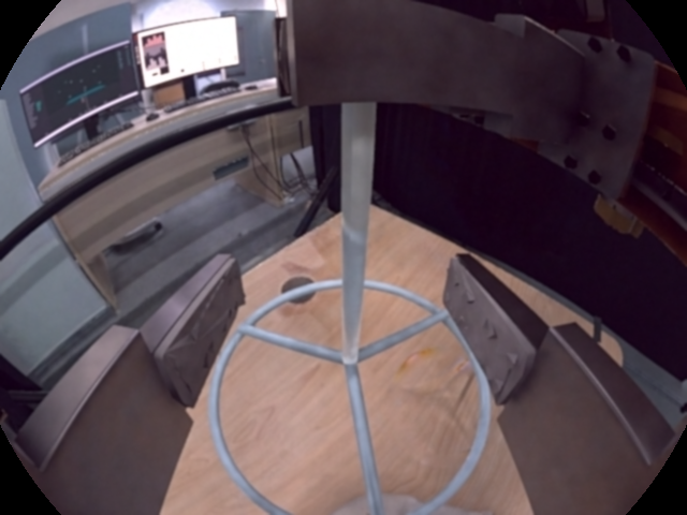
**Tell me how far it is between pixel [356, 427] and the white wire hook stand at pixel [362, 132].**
96 millimeters

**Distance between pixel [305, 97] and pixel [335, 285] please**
134 millimeters

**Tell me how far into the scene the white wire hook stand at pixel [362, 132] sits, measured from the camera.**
43 millimeters

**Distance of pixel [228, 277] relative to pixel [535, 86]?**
82 millimeters

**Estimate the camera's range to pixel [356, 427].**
85 millimeters

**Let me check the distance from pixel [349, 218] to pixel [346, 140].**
17 millimeters

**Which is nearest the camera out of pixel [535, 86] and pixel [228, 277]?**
pixel [535, 86]

